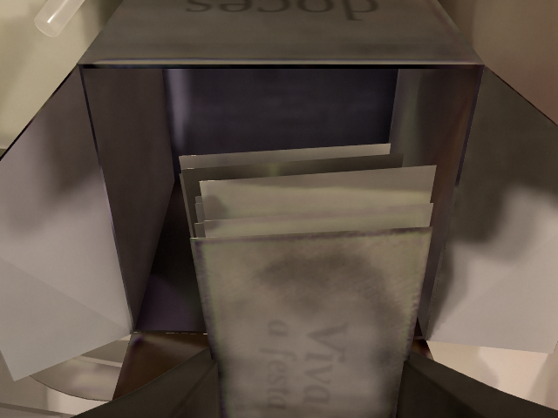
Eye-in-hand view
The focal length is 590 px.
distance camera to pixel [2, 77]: 7.2 in
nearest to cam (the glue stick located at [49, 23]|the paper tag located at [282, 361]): the paper tag
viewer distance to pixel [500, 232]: 4.8 in
